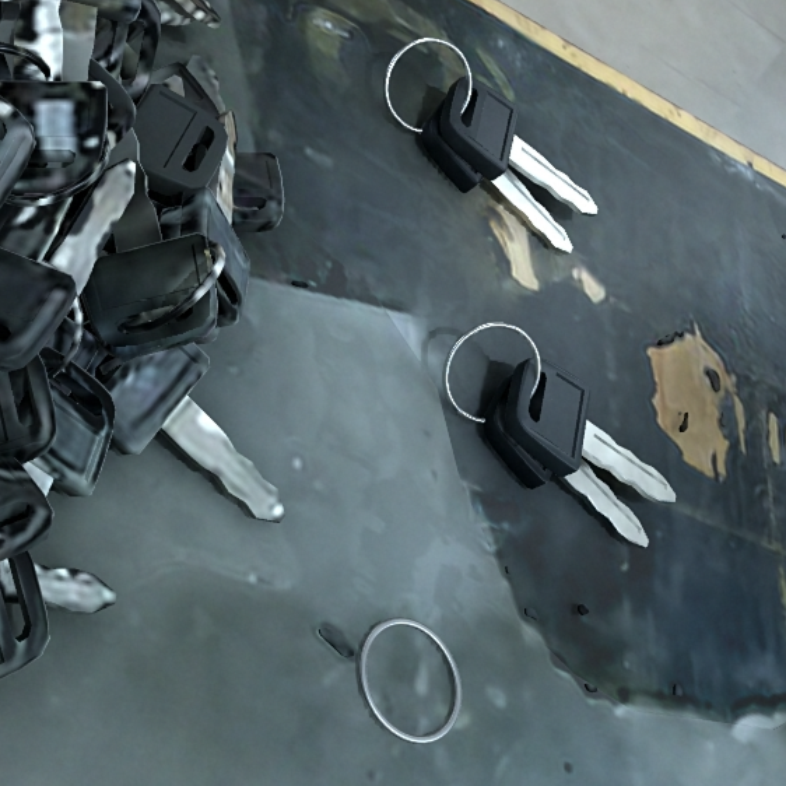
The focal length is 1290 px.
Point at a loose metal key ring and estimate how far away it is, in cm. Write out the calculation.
Location: (421, 739)
Opposite edges: (389, 618), (430, 742)
Apparent size = sqrt((430 - 389)**2 + (742 - 618)**2) = 131 px
Actual size ~ 2.6 cm
Depth = focal length * actual size / apparent size = 1290 * 2.6 / 131 = 25.6 cm
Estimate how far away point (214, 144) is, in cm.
27.3
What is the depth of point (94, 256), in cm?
24.6
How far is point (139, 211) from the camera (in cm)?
25.3
